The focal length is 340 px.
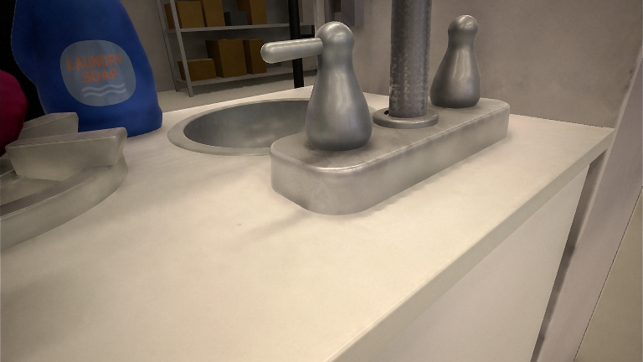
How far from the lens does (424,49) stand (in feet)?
0.530

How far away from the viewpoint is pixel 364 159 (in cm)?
13.4

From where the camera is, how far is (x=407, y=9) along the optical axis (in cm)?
15.5

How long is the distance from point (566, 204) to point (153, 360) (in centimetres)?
24.2

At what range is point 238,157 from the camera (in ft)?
0.651

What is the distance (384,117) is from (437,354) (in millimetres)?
112

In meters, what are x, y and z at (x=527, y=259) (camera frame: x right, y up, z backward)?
(0.117, -0.044, -0.191)

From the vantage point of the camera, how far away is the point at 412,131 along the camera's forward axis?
6.49 inches

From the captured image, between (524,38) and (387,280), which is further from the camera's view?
(524,38)

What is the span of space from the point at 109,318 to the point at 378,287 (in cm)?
7.3

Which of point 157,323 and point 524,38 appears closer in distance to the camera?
point 157,323

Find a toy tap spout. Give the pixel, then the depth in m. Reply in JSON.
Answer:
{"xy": [413, 54], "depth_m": 0.161}

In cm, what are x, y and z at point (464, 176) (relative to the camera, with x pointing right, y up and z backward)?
(6.7, 0.2, -15.9)

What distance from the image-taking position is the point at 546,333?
28.9cm

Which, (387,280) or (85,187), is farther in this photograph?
(85,187)

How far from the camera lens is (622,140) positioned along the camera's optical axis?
0.800 feet

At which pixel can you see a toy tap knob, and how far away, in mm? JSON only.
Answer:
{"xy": [339, 83], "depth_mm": 136}

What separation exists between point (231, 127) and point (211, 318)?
0.258 m

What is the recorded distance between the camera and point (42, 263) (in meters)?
0.113
